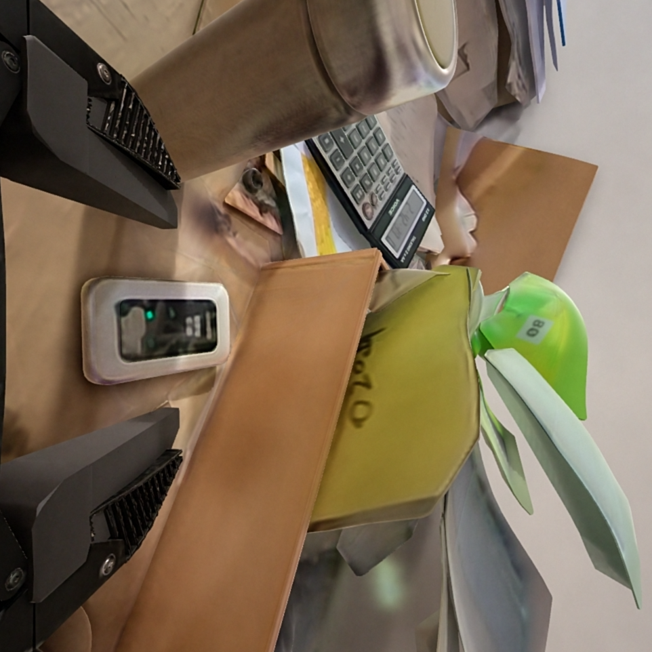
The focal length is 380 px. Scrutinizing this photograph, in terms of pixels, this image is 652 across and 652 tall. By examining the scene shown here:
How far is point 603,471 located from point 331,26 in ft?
0.667

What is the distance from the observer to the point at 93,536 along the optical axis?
0.109 meters

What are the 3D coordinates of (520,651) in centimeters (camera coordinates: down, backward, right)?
(14.5, -17.2, 8.7)

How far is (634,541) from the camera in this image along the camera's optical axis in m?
0.153

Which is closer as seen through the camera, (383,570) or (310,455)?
(310,455)

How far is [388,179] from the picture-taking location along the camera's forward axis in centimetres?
44.7

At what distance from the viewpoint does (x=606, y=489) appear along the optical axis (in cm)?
15.8

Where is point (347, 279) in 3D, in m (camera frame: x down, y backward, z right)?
(-0.034, -0.272, 0.015)

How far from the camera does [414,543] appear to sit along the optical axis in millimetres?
281

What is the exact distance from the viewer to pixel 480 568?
0.186 meters

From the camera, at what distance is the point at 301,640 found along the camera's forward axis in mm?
254

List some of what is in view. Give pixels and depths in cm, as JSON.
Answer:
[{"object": "olive-yellow bag", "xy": [382, 451], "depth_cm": 20.2}, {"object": "white rounded rectangular box", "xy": [194, 312], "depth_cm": 25.8}, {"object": "folder", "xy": [531, 78], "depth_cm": 56.6}, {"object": "orange-brown open container", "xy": [266, 499], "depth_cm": 22.6}]

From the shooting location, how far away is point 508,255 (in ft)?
1.646

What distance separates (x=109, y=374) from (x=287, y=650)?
0.186 meters

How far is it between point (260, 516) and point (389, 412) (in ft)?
0.319

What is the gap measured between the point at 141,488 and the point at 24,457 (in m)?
0.037

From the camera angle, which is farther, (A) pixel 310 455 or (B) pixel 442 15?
(A) pixel 310 455

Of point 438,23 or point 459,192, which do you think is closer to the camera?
point 438,23
